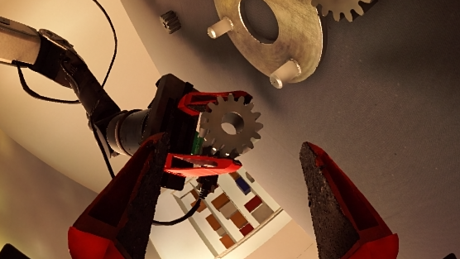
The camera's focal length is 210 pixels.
**Question:** Move the end effector until it points at the silver carrier plate at 286,58 — how far in each direction, sideways and vertical?
**Answer:** Right: 1.8 inches / up: 1.0 inches

**Question:** Which way is the spot at 122,125 from the fingertips, left or right, and how far?
**Answer:** Left: 5.0 inches

**Question:** Quick one: fingertip distance to the silver planetary gear at 234,144?
**Answer:** ~1.1 inches

**Question:** Shift the hand to face the spot at 297,184: how much over and up or down?
**Answer:** Right: 5.6 inches / down: 9.5 inches

**Question:** From the fingertips, how far forward (along the gripper axis) is the silver carrier plate at 286,58?
**Answer:** ~3.9 inches

